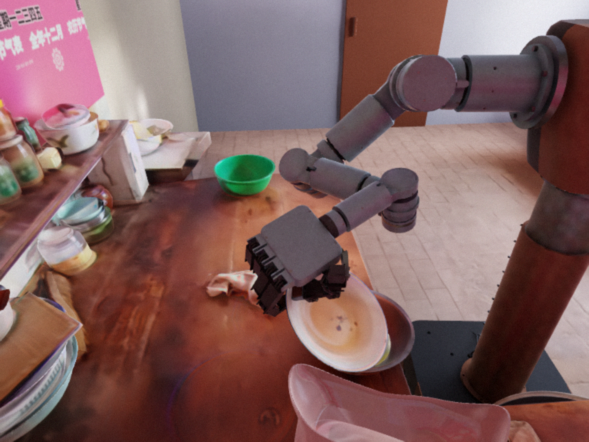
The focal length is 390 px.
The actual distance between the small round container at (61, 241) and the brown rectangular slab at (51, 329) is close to 44.3 centimeters.
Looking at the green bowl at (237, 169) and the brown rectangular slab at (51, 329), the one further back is the green bowl.
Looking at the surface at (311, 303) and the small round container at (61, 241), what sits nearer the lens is the surface at (311, 303).
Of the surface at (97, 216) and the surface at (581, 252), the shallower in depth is the surface at (581, 252).
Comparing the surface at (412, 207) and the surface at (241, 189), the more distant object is the surface at (241, 189).
